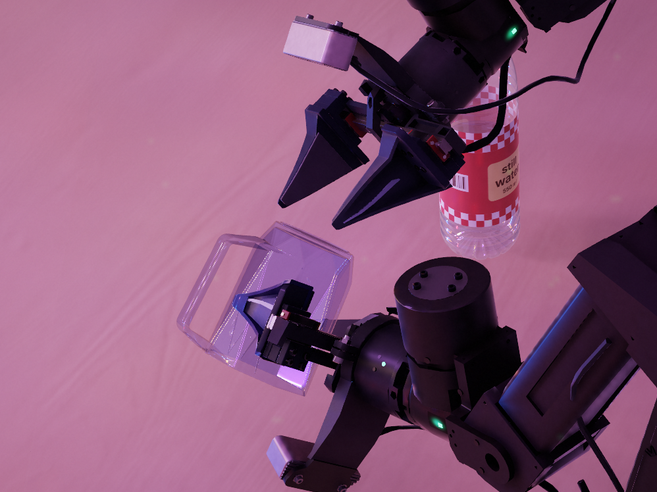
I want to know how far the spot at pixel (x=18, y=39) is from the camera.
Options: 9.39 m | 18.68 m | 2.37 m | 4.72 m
2.37 m
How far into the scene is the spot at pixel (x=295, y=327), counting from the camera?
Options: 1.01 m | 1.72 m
1.72 m
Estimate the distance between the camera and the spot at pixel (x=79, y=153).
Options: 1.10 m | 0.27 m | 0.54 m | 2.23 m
2.23 m
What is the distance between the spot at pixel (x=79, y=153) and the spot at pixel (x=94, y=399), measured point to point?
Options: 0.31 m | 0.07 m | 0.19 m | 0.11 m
0.31 m
